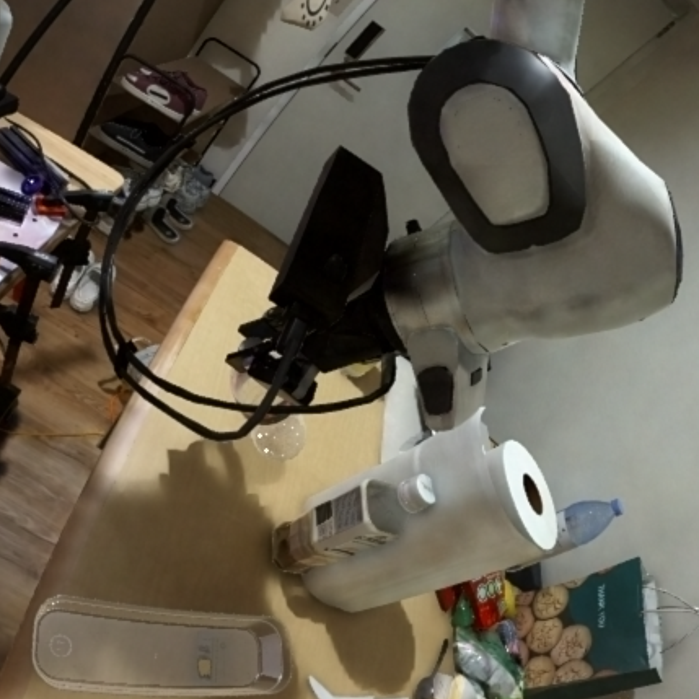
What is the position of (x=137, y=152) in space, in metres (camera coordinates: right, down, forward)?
(-0.679, -0.685, 1.400)

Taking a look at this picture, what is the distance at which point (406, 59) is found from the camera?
0.255 m

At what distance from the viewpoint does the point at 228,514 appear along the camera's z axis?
511mm

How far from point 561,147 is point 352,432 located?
0.605 metres

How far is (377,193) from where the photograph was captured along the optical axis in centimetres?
30.0

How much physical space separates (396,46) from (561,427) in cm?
166.2

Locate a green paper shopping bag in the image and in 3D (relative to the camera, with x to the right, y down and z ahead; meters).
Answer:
(610, 637), at (0.451, 0.444, 0.603)

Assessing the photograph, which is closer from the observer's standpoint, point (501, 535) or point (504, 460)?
point (501, 535)

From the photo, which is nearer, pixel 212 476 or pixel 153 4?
pixel 212 476

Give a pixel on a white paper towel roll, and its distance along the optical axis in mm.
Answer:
(479, 492), 394 mm

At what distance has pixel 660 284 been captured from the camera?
0.696 ft

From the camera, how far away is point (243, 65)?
189.1cm

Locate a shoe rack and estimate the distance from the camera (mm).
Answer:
[220, 93], 1687 mm

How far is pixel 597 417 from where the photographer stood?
1092 mm

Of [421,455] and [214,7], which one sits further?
[214,7]

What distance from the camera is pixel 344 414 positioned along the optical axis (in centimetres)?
76.0

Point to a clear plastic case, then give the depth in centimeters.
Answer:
[103, 659], 31.8 centimeters

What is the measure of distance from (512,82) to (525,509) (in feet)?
1.164

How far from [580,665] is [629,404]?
0.642 metres

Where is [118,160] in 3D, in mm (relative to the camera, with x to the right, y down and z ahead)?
(-903, -801, 1681)

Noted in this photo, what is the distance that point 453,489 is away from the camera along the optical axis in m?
0.414
